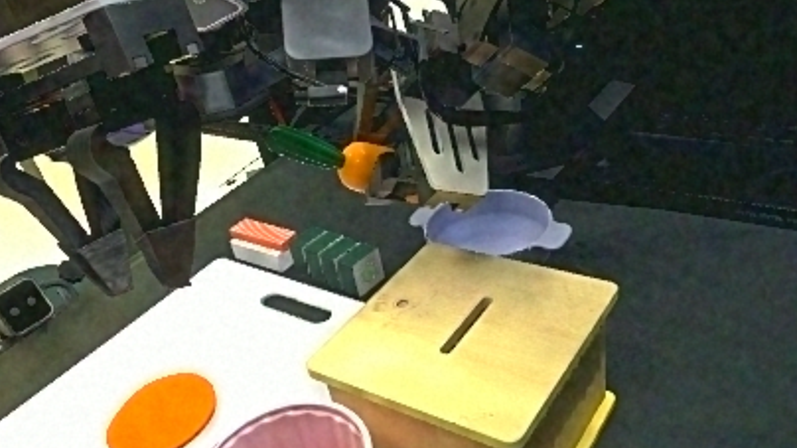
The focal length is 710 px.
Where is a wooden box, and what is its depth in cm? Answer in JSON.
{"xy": [472, 403], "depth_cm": 39.7}
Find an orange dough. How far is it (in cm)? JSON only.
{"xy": [188, 407], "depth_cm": 56.6}
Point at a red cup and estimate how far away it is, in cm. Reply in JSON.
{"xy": [322, 445], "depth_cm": 42.9}
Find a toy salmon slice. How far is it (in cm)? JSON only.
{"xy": [247, 227], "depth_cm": 75.0}
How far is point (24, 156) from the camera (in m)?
0.320
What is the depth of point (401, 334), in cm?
45.4
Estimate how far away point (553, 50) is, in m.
0.405
